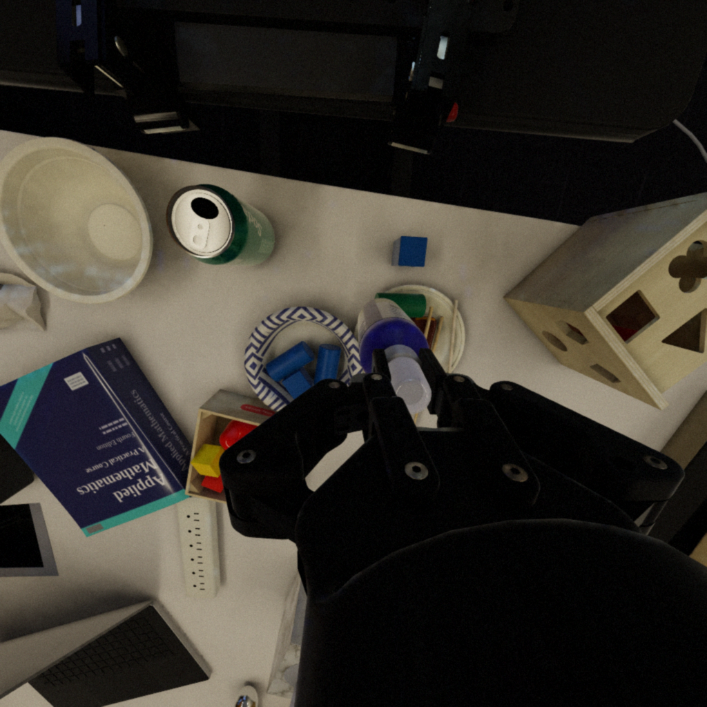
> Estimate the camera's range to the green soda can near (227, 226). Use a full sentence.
The estimated depth of the green soda can near (227, 226) from the camera is 24.3cm.
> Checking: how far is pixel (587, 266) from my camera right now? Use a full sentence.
The camera's distance to pixel (587, 266) comes out to 28.8cm.
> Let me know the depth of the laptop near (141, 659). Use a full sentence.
From the viewpoint of this photo, the laptop near (141, 659) is 55.3cm away.
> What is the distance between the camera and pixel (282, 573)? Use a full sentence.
Seen from the camera, pixel (282, 573) lies at a depth of 51.1cm.
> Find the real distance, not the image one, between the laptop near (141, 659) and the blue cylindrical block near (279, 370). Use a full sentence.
Going straight from the laptop near (141, 659) to the blue cylindrical block near (279, 370) covers 66.7cm.
